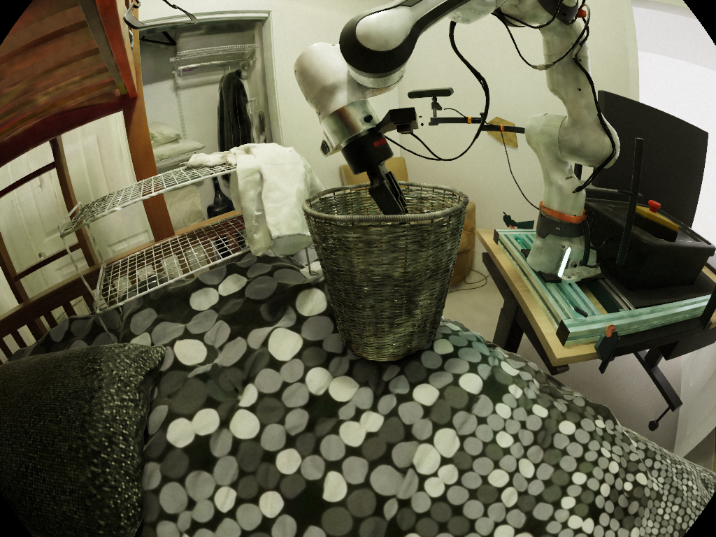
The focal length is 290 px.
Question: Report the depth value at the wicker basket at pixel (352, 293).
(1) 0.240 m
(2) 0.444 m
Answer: (2)

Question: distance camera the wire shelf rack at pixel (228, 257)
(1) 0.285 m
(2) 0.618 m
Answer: (2)

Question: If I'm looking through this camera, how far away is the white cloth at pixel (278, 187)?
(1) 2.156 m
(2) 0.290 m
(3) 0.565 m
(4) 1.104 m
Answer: (3)

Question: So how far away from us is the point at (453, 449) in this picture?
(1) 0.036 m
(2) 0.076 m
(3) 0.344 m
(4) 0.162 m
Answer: (3)

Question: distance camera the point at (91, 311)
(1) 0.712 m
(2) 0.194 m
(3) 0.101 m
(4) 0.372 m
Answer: (1)

